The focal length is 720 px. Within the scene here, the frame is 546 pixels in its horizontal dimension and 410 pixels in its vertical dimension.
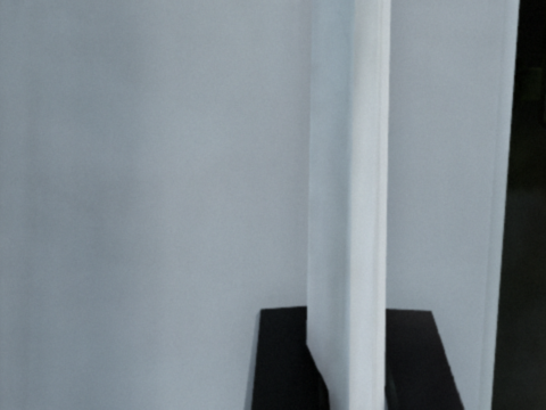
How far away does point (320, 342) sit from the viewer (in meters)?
0.064

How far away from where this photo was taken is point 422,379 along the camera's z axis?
2.50 inches

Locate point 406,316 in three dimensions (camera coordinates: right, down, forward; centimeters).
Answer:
(1.4, 1.1, 7.3)

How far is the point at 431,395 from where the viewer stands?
0.201 ft

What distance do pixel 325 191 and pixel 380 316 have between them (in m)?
0.011

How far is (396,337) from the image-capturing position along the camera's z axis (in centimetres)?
6.9

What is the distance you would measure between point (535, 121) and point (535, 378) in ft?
1.257

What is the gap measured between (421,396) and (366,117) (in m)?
0.025

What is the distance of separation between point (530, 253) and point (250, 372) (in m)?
1.021

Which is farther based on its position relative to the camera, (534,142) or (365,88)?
(534,142)

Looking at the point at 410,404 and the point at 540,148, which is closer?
the point at 410,404

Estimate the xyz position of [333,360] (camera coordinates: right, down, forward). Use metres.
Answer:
(0.005, 0.013, 0.060)

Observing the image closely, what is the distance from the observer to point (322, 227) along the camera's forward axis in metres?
0.062

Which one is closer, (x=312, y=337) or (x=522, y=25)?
(x=312, y=337)

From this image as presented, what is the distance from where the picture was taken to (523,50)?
95.6cm

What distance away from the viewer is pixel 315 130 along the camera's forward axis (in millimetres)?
63

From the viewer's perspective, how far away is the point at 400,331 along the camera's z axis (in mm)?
70
